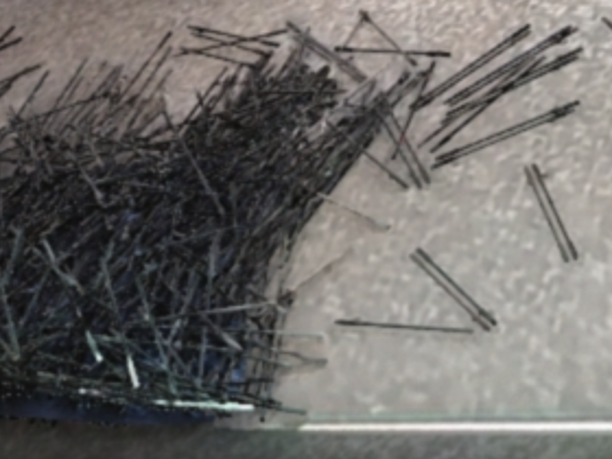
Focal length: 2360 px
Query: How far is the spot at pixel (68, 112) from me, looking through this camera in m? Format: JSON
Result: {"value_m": 2.05}
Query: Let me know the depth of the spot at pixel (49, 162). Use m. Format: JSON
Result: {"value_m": 1.94}
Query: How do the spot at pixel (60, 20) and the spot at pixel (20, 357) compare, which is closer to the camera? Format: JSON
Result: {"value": "spot at pixel (20, 357)"}
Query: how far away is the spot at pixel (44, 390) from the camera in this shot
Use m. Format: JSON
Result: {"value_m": 1.73}
